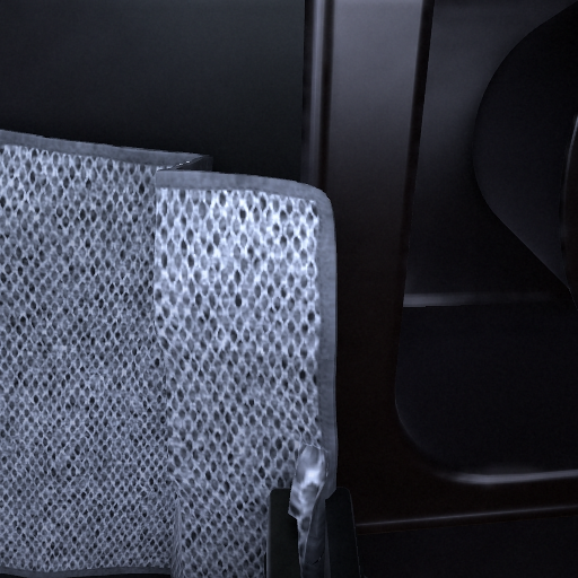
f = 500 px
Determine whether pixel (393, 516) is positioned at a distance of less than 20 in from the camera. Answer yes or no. Yes.
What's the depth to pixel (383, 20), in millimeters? Approximately 156 mm.
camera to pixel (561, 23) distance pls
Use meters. Approximately 0.265 m.
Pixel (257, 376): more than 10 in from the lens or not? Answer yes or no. No.
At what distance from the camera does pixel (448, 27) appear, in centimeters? Approximately 32.7 cm.
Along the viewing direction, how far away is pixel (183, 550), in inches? Approximately 6.2 in.
